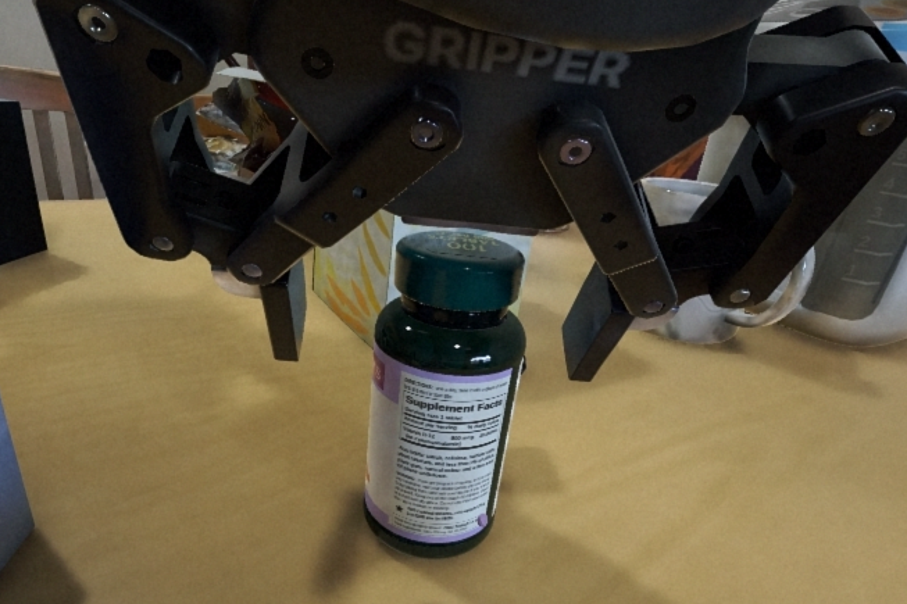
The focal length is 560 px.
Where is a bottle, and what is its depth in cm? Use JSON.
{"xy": [438, 376], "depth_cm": 16.6}
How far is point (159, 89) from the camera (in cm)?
9.1
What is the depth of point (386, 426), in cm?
18.2
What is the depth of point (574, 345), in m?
0.173
